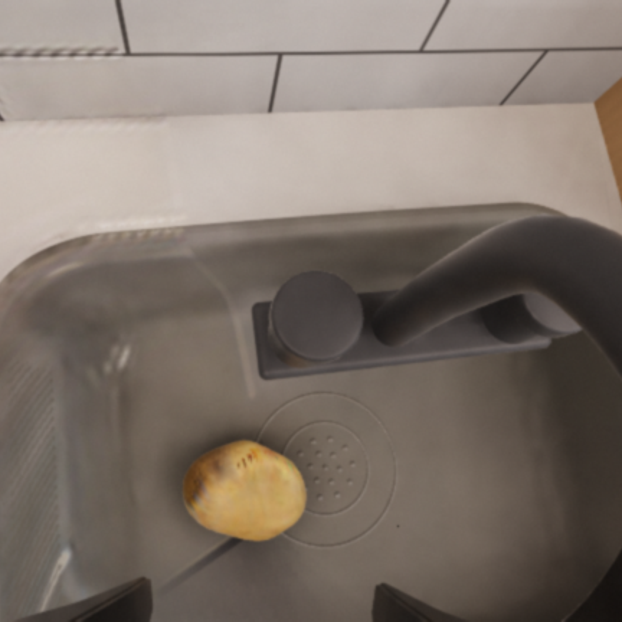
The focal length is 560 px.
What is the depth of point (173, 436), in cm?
23.8
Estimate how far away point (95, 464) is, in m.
0.231
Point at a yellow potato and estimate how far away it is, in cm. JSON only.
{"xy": [242, 504], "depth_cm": 20.9}
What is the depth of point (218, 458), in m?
0.215
